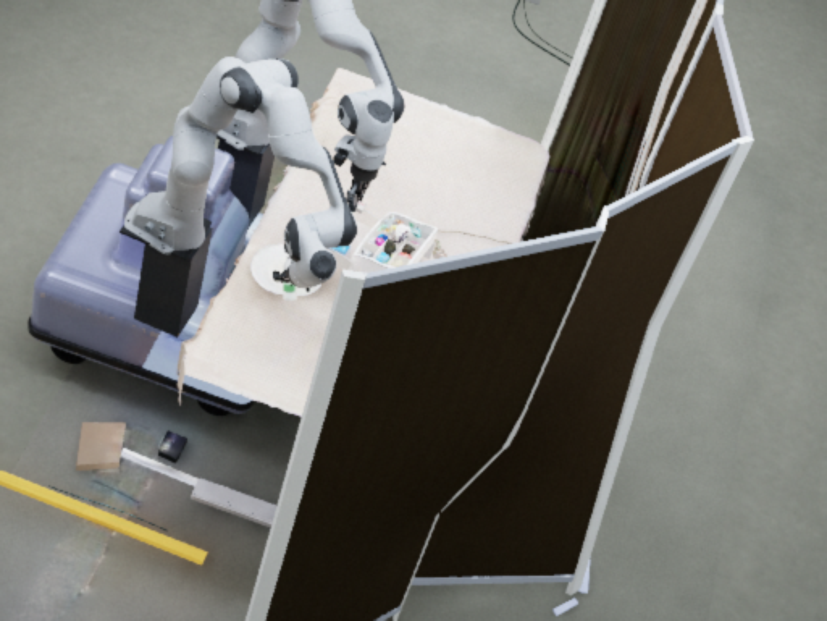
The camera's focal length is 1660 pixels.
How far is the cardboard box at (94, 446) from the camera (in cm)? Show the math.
Real span ≈ 12.5 cm
Edge pixels: (79, 446), (122, 446)
Span in the image = 122 - 79 = 43 px
Distance from the camera = focal length × real span / span in the image = 1660 × 12.5 / 43 = 482.6 cm
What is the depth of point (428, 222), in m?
4.871
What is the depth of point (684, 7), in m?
4.736
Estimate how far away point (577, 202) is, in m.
5.522
